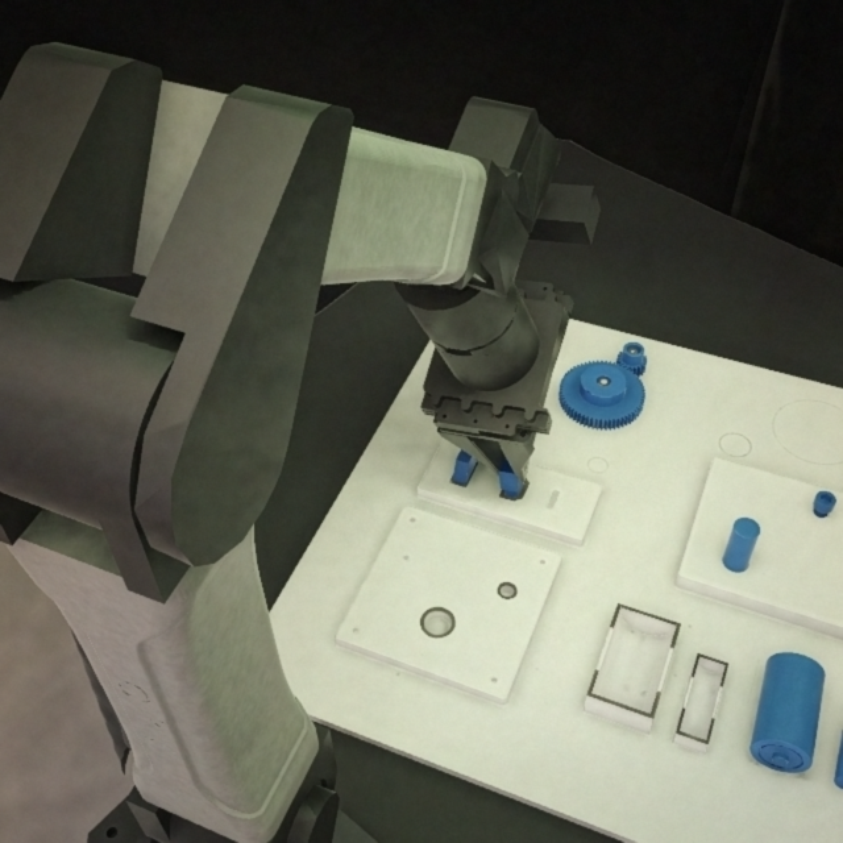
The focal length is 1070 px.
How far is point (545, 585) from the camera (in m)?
0.670
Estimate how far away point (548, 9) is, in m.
1.280
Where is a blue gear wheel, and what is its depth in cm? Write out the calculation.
Location: (626, 387)
Edge pixels: (558, 391), (644, 399)
Size in pixels = √((644 − 558)² + (399 − 391)²) = 86 px
True size ≈ 6.2 cm
Depth = focal length × true size ÷ size in pixels = 1070 × 6.2 ÷ 86 = 77.1 cm
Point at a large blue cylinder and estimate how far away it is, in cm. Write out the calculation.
Location: (781, 726)
Edge pixels: (778, 770), (800, 654)
Size in pixels = √((800 − 778)² + (770 − 654)²) = 118 px
True size ≈ 6.5 cm
Depth = focal length × true size ÷ size in pixels = 1070 × 6.5 ÷ 118 = 58.9 cm
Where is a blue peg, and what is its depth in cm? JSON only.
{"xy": [742, 547], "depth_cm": 64.9}
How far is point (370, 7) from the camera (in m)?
1.216
